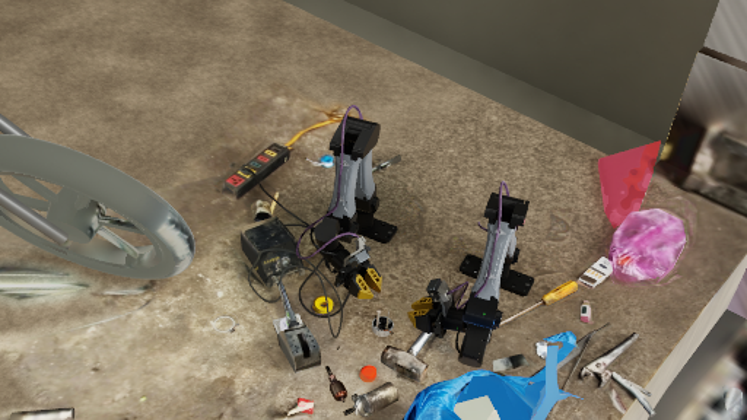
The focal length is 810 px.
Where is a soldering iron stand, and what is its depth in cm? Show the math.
Location: (299, 352)
Opposite edges: (288, 325), (310, 368)
Apparent span = sqrt((310 - 288)^2 + (368 - 325)^2) = 48 px
True span: about 11.7 cm
Distance from the camera = focal length * true span / apparent span = 810 * 11.7 / 48 = 197.4 cm
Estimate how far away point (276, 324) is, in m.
2.06
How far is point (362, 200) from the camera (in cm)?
223.1
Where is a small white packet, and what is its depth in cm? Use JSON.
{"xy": [603, 264], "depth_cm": 226.4}
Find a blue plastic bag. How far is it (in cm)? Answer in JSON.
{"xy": [464, 394], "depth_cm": 177.3}
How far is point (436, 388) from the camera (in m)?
1.66
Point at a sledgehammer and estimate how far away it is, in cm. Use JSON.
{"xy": [390, 358], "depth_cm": 195.7}
